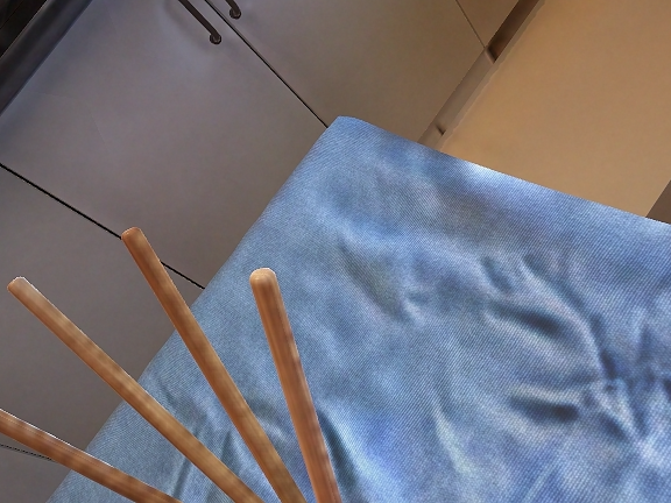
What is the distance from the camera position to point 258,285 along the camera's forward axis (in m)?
0.140

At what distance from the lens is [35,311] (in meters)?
0.202

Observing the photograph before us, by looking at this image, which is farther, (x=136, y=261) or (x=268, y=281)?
(x=136, y=261)

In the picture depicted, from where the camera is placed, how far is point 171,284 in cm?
18.8

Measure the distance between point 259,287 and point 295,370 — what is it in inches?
0.98

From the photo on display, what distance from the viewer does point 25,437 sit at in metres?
0.214

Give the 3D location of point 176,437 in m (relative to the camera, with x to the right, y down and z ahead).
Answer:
(-0.051, 0.060, 0.214)

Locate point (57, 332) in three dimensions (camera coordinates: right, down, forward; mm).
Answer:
(-84, 25, 204)

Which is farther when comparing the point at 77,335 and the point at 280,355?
the point at 77,335

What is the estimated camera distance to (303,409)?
159mm

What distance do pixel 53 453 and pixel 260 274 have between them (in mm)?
122

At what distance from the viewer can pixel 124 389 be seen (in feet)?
0.686

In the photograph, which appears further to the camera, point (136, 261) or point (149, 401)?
point (149, 401)

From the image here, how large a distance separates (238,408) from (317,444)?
1.64 inches

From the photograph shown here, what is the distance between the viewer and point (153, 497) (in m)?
0.224

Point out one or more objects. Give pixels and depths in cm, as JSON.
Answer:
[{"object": "wooden chopstick", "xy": [192, 330], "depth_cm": 19.1}]

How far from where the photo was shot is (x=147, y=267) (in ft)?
0.604
